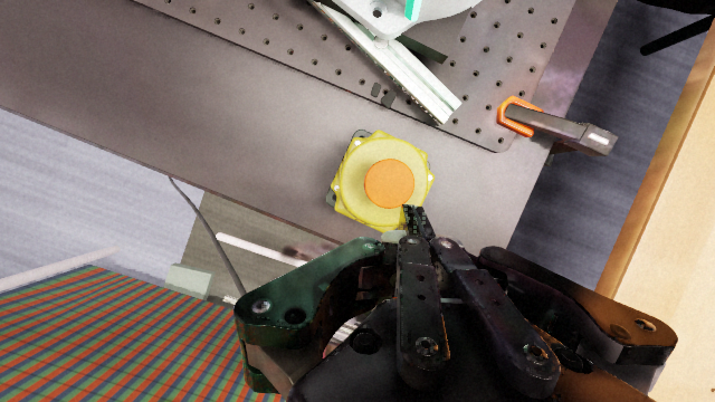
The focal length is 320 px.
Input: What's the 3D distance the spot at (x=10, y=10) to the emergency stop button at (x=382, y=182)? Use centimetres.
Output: 41.4 cm
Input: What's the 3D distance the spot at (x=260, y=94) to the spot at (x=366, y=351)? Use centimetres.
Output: 30.4 cm
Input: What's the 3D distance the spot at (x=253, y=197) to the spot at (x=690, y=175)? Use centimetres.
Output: 45.3 cm
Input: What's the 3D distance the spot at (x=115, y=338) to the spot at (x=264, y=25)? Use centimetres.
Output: 83.8 cm
